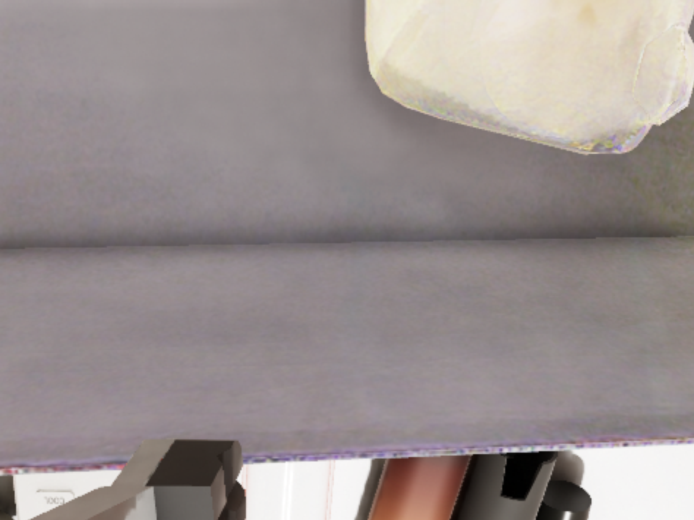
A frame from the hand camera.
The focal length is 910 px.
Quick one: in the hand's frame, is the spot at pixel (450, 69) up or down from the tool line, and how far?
57 mm up

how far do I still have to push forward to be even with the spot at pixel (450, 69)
Approximately 108 mm

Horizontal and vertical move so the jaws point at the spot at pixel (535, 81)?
15 mm right / 54 mm up

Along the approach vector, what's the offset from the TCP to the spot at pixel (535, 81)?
Approximately 103 mm

